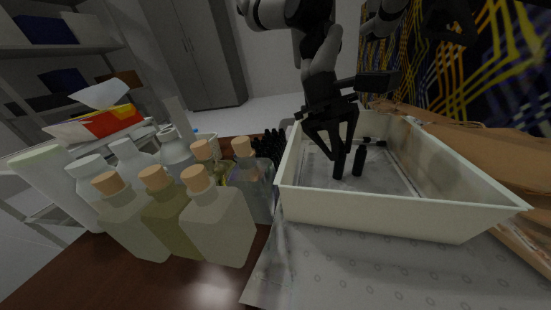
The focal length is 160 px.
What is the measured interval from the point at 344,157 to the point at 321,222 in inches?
4.79

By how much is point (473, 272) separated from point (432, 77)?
2.181 feet

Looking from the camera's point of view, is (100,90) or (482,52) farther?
(482,52)

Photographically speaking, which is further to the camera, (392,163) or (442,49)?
(442,49)

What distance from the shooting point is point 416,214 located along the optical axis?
0.177 meters

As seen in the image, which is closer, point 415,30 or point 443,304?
point 443,304

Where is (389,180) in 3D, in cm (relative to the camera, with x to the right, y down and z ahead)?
(21.6, 4.8, 31.0)

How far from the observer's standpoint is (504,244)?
0.667 feet

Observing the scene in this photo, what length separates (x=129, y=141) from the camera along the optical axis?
275 mm

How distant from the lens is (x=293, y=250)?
236mm

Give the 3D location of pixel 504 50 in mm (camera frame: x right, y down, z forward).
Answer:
(537, -245, 386)

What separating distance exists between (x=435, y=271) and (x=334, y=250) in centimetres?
11.6

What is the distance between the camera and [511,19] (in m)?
0.367

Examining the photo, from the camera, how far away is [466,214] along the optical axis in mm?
162

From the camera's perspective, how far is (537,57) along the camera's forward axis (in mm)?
356

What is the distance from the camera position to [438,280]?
0.634 ft

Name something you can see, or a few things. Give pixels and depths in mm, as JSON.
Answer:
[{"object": "square bottle", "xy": [110, 186], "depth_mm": 212}, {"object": "small black bottle", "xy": [336, 169], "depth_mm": 308}]

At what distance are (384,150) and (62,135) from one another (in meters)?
0.765
